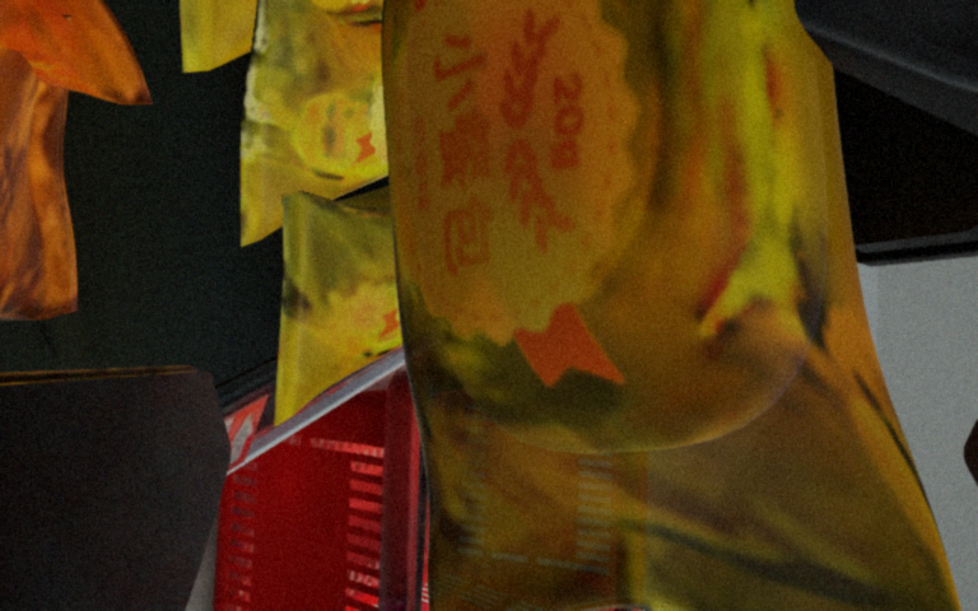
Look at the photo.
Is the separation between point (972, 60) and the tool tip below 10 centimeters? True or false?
true
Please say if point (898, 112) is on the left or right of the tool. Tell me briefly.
Confirmed: right.
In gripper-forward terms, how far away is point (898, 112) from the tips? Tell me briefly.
Something like 8.7 centimeters.
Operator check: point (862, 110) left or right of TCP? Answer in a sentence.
I'd say right.
